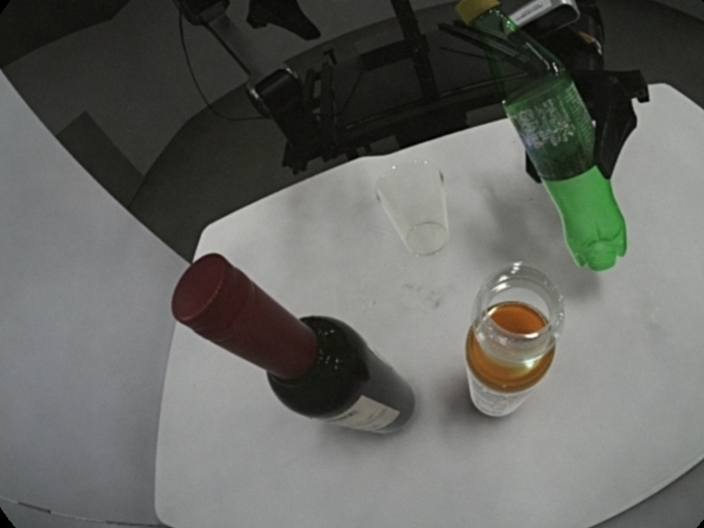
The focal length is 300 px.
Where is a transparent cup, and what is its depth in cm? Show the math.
Location: (403, 193)
Endpoints: (396, 165), (446, 244)
Size in pixels = √((446 - 396)² + (244 - 165)²) = 93 px
True size ≈ 11.0 cm
Depth = focal length · true size / size in pixels = 300 · 11.0 / 93 = 35.5 cm
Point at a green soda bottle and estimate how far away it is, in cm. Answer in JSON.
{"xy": [517, 79], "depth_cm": 15.0}
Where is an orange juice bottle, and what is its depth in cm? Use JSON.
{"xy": [504, 372], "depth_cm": 12.4}
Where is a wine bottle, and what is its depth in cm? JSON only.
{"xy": [330, 364], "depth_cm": 13.9}
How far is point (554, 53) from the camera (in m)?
0.19
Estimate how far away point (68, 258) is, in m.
0.30
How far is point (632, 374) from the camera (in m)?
0.18
